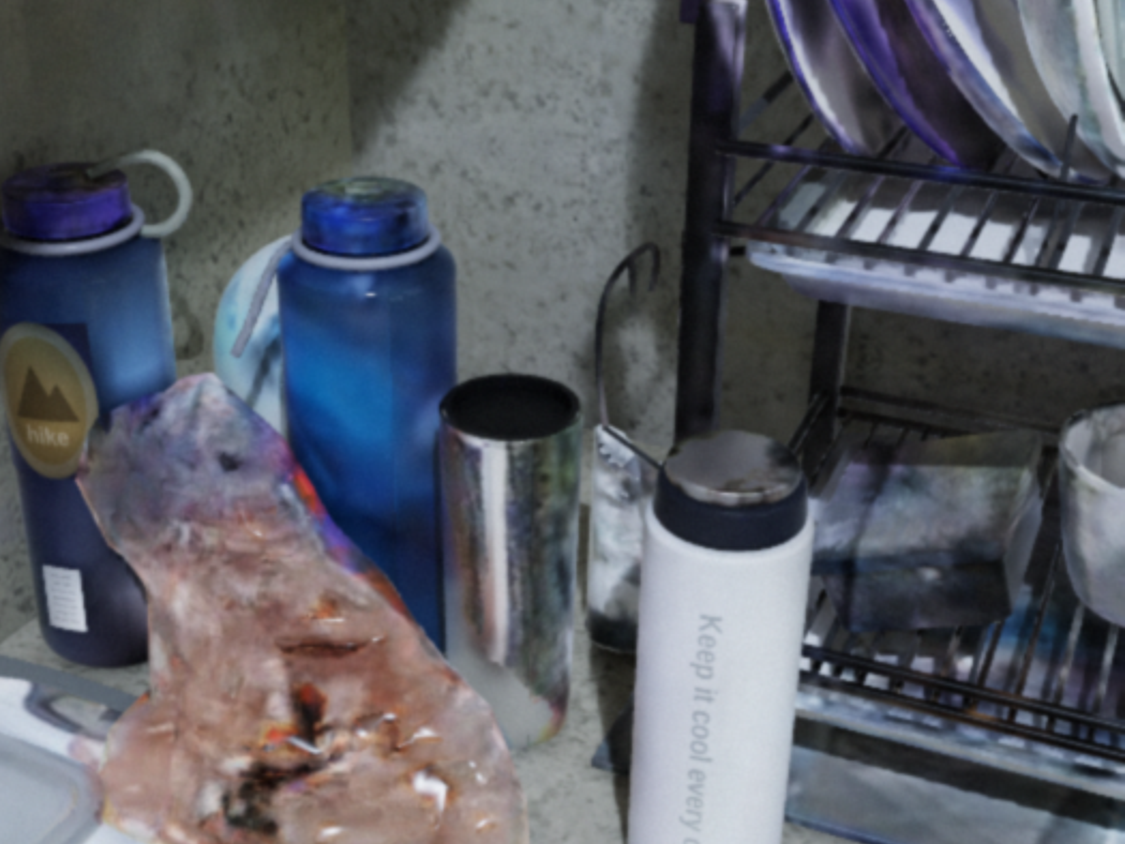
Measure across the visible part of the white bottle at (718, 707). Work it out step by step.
Actual size ≈ 7.1 cm
Endpoints: (634, 701), (794, 714)
Size in the image = sqrt((794 - 634)^2 + (714 - 701)^2) = 161 px
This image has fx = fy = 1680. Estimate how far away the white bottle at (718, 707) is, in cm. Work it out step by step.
Distance from the camera = focal length * actual size / size in the image = 1680 * 7.1 / 161 = 74.1 cm
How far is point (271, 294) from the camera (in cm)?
101.1
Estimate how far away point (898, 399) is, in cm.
102.9
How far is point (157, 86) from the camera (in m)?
0.998
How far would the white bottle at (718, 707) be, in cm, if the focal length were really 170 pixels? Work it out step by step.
Distance from the camera = focal length * actual size / size in the image = 170 * 7.1 / 161 = 7.5 cm
